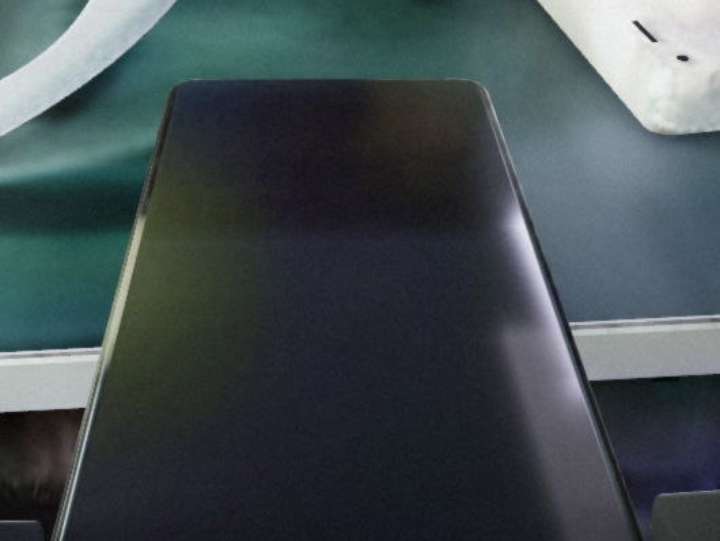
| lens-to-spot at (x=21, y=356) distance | 19.6 centimetres |
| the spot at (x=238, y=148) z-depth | 15.5 centimetres |
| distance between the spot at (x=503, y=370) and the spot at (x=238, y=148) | 7.0 centimetres |
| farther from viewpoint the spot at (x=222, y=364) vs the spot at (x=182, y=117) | the spot at (x=182, y=117) |
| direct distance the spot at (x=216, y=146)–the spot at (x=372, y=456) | 7.6 centimetres |
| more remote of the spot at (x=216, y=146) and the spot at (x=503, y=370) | the spot at (x=216, y=146) |
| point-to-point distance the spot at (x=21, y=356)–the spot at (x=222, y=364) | 10.4 centimetres |
